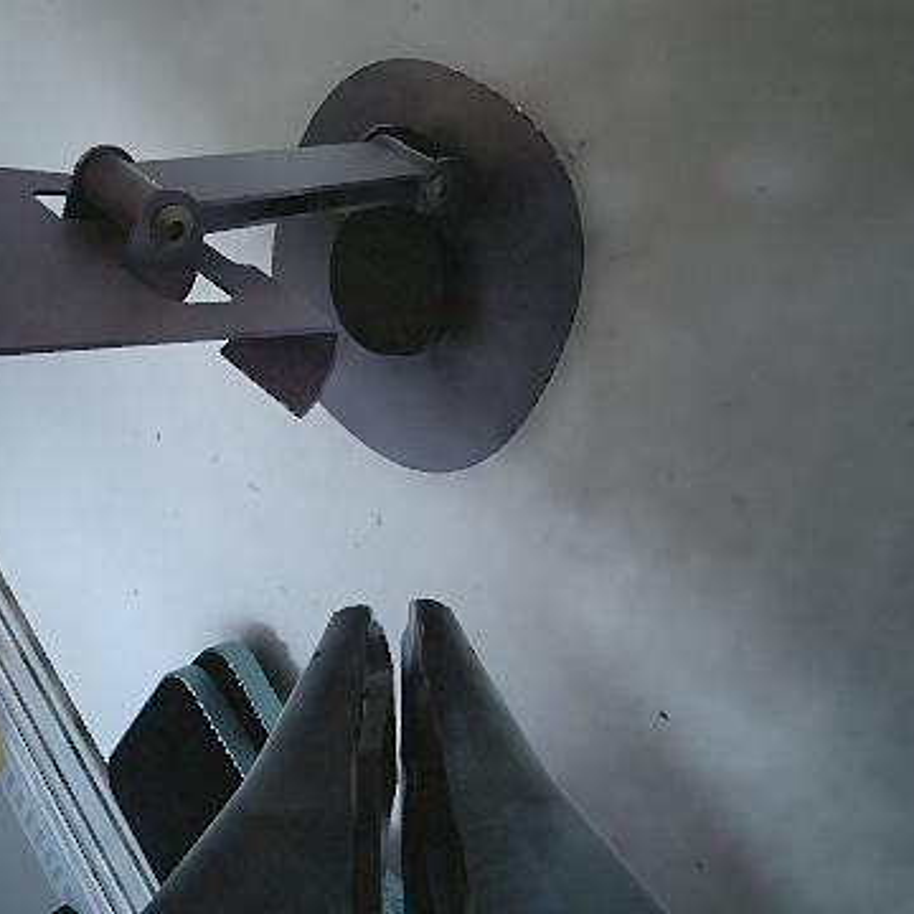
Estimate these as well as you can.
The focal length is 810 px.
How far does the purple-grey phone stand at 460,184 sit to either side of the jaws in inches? Around 0.5 inches to the right.
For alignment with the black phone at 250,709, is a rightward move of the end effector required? no
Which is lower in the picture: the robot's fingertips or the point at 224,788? The point at 224,788 is lower in the picture.
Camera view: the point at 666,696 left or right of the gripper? My answer: right.
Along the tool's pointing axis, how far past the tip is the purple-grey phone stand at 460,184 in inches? Approximately 3.8 inches.
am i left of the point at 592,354 yes
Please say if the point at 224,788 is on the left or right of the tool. Looks like left.
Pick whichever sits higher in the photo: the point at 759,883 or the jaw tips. In the photo, the jaw tips appear higher than the point at 759,883.
